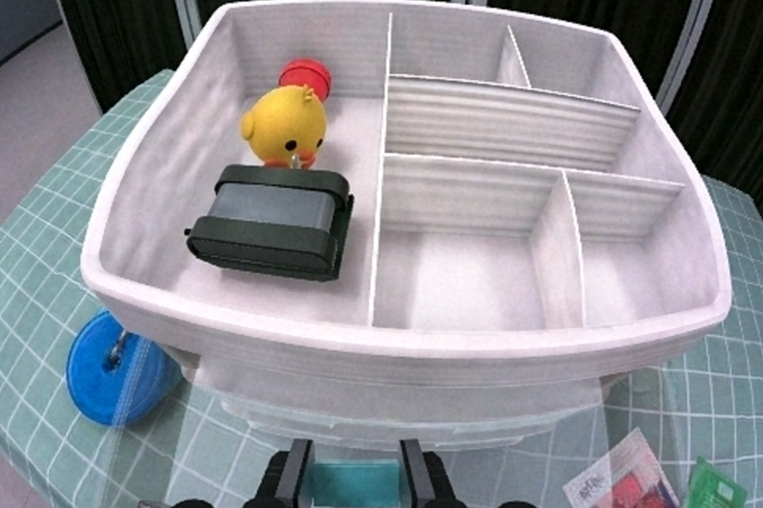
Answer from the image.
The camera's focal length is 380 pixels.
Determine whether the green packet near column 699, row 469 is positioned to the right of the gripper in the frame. yep
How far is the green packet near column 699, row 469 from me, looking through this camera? 181 mm
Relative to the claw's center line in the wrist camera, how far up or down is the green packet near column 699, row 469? down by 139 mm
